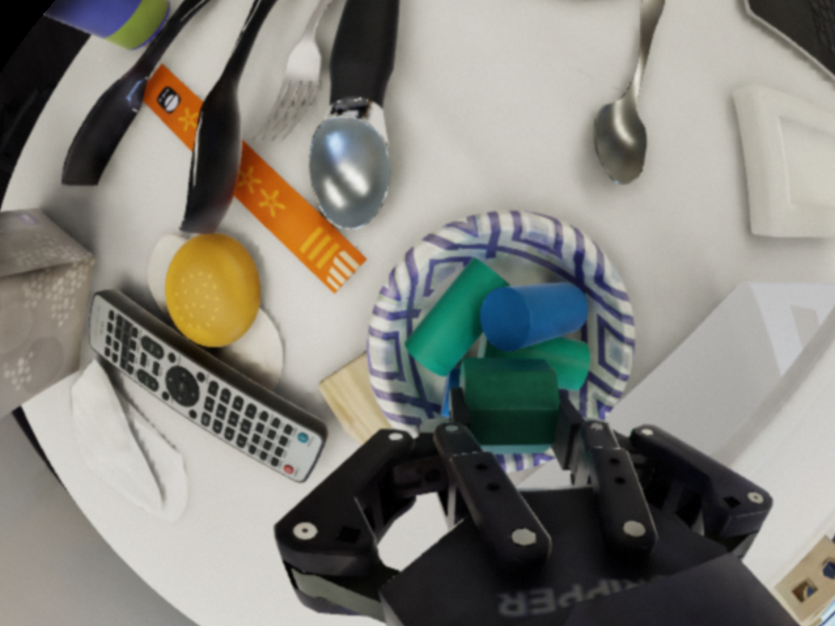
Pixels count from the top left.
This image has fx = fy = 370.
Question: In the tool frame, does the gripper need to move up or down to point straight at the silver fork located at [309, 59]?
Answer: To aim directly at the silver fork located at [309, 59], the end effector must shift, in its own frame, up.

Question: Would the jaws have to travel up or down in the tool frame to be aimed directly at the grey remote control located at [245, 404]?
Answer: In the gripper's own frame, pointing straight at the grey remote control located at [245, 404] requires the gripper to move down.

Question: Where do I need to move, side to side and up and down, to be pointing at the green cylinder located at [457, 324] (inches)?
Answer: Adjust 0.8 in to the left and 1.3 in up.

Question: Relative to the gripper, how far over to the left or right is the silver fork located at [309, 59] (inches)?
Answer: 4.1 in to the left, roughly.

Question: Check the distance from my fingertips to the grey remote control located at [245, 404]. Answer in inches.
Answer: The fingertips are 6.2 in from the grey remote control located at [245, 404].

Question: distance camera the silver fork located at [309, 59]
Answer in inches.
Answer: Maybe 6.0 in.

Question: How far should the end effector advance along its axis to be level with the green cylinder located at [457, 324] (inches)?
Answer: Something like 1.0 in.

